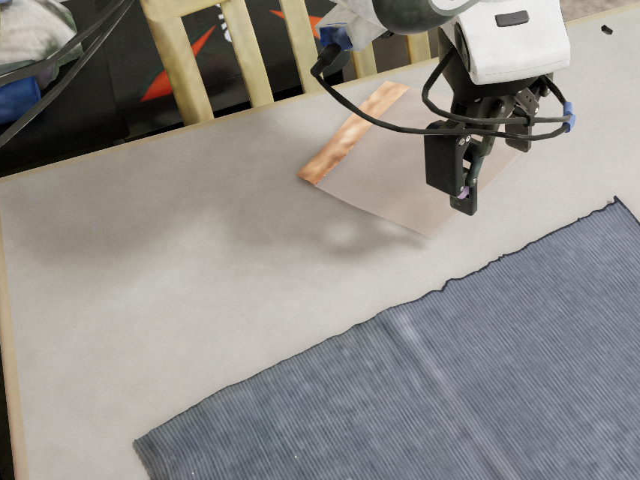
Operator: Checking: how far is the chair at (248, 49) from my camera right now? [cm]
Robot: ~111.8cm
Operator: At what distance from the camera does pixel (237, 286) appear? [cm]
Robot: ~91.0cm
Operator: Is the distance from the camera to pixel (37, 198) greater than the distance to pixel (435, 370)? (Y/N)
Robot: Y
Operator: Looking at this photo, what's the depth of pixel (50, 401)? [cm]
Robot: ~85.8cm
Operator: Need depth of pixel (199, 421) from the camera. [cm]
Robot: ~82.7cm
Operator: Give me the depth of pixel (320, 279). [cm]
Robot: ~90.4cm
